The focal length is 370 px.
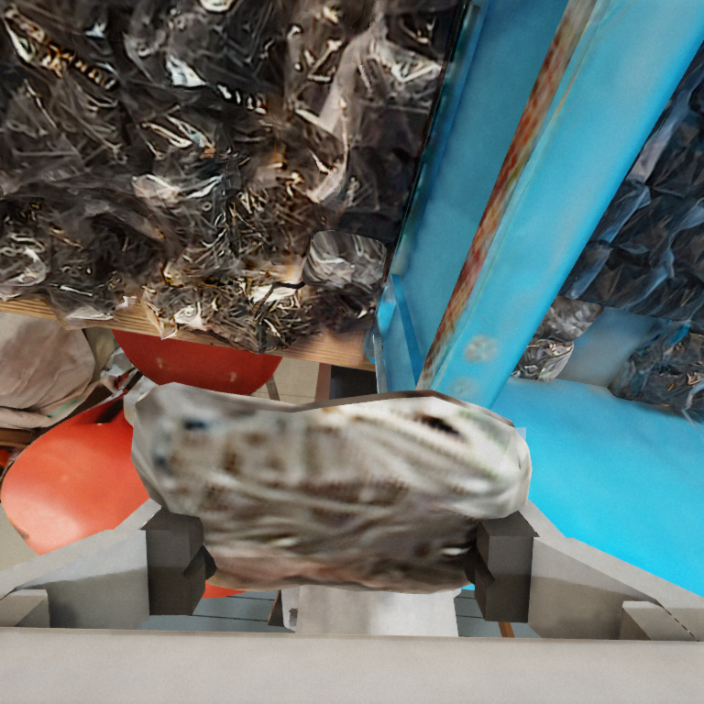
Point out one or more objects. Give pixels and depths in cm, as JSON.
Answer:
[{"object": "plastic packet", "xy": [426, 453], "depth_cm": 6.7}, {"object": "loose piled packet", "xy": [190, 267], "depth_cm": 31.6}]

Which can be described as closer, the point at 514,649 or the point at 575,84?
the point at 514,649

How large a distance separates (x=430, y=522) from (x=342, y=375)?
43.2cm

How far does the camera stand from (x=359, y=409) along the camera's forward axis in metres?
0.068

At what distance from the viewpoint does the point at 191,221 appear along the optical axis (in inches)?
11.34

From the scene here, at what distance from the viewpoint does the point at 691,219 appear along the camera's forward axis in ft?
1.037

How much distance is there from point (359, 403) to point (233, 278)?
0.308 metres

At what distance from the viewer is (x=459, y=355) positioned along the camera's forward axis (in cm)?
13.4

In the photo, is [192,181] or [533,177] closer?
[533,177]

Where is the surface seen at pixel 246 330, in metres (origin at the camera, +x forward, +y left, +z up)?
(0.385, 0.111, 0.023)

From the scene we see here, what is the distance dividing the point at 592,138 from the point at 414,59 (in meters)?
0.195

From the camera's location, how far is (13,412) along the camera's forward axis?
0.825 m

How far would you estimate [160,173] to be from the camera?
0.883 ft

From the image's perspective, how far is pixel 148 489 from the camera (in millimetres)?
80

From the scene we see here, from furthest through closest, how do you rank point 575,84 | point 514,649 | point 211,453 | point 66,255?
1. point 66,255
2. point 575,84
3. point 211,453
4. point 514,649

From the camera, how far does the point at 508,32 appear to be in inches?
8.06

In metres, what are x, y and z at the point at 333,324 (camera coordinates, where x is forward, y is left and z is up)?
(0.378, 0.019, 0.028)

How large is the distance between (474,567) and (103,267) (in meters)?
0.382
